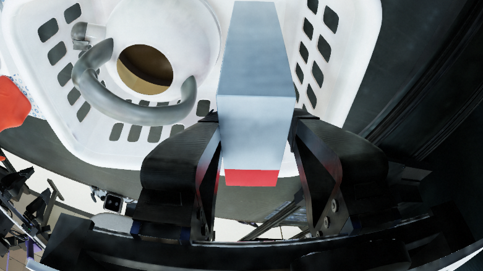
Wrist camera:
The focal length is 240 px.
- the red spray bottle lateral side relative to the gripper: left
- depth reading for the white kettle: 25.2 cm
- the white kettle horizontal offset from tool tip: left: 11.2 cm
